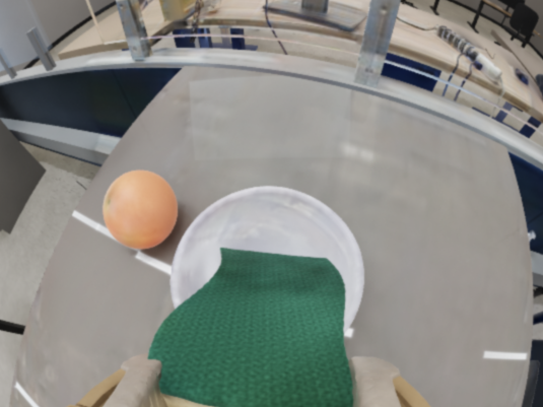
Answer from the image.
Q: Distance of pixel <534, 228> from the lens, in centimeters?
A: About 55.0 cm from the camera.
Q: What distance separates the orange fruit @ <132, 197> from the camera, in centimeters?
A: Its depth is about 18.9 cm.
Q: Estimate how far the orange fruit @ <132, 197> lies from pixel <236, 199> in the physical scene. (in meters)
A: 0.089 m
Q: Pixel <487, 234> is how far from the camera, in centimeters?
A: The camera is 23.4 cm from pixel <487, 234>.
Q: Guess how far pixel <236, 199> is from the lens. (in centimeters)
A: Roughly 18.7 cm from the viewpoint.
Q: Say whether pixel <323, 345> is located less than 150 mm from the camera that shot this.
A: Yep.
